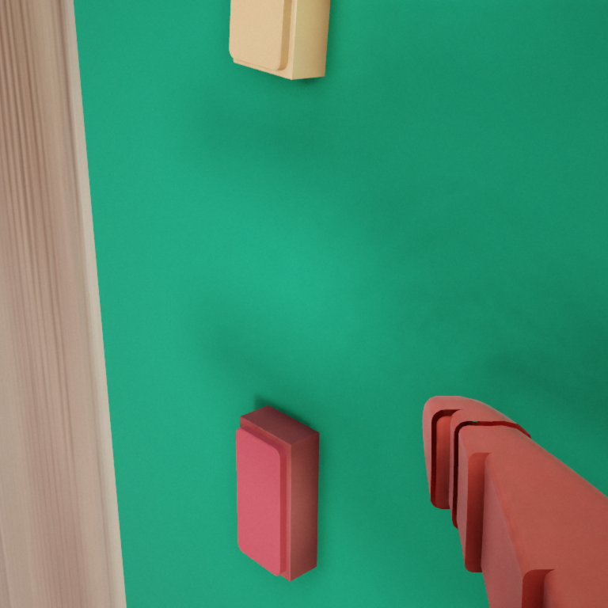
How far into the scene is the red toy brick located at (287,545), counting from the camera?
about 189 mm
What's the biggest dimension of the red toy brick located at (287,545)?
about 34 mm
the red toy brick located at (287,545) how wide
about 17 mm
